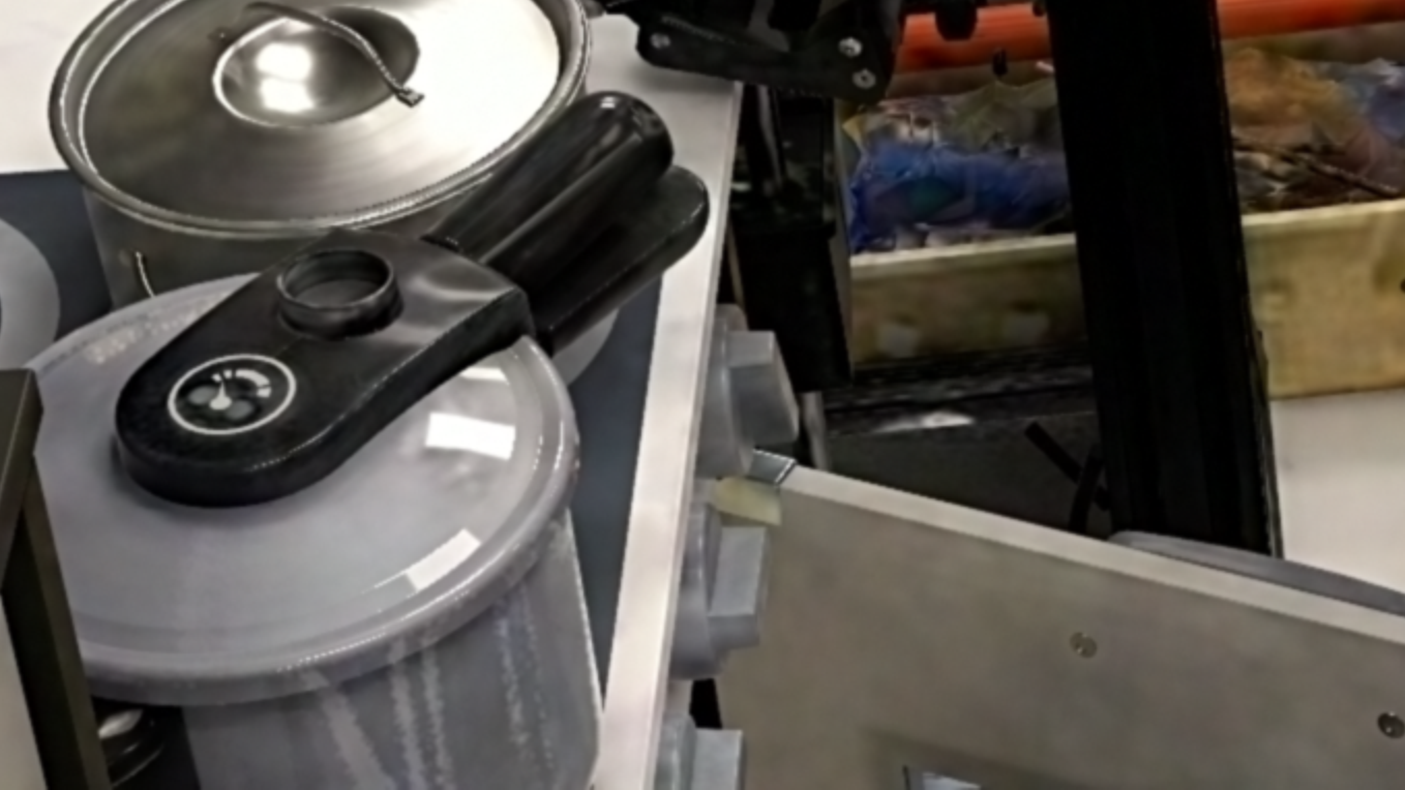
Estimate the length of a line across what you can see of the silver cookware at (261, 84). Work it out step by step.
Actual size ≈ 12.0 cm
Edges: (49, 127), (584, 20)
Size in pixels = √((584 − 49)² + (127 − 20)²) = 546 px
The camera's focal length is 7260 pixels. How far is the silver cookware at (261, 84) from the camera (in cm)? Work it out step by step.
Depth = focal length × actual size / size in pixels = 7260 × 12.0 / 546 = 159.6 cm
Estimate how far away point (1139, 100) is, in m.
1.811
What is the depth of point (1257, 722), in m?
1.677
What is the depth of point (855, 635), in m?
1.733
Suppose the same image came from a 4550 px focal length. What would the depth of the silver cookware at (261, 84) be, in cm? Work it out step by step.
Depth = focal length × actual size / size in pixels = 4550 × 12.0 / 546 = 100.0 cm
